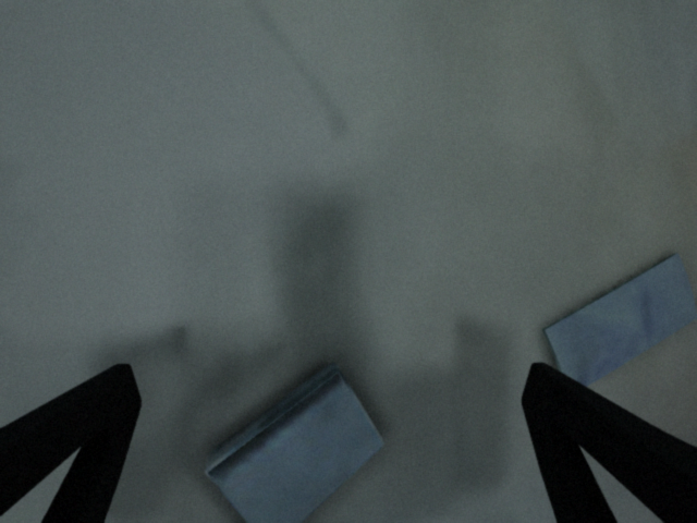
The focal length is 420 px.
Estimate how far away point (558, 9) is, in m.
0.17
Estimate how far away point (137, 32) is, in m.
0.14
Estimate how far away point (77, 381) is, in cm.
14.3
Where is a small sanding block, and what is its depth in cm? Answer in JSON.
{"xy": [263, 466], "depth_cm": 15.0}
